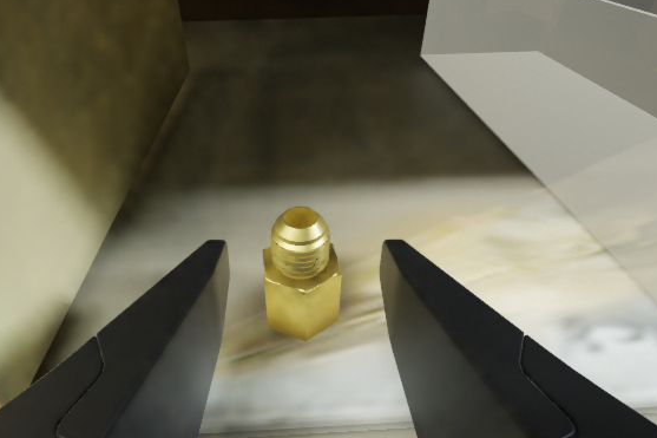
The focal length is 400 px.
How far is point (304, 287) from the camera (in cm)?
9.2
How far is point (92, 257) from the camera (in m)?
0.124
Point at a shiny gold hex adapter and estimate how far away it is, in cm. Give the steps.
Position in the image: (310, 286)
Endpoints: (297, 206), (307, 341)
Size in the image = √((307 − 297)² + (341 − 206)²) = 135 px
Real size ≈ 3.4 cm
Distance from the camera = focal length × real size ÷ size in the image = 400 × 3.4 ÷ 135 = 10.1 cm
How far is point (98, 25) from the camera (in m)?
0.135
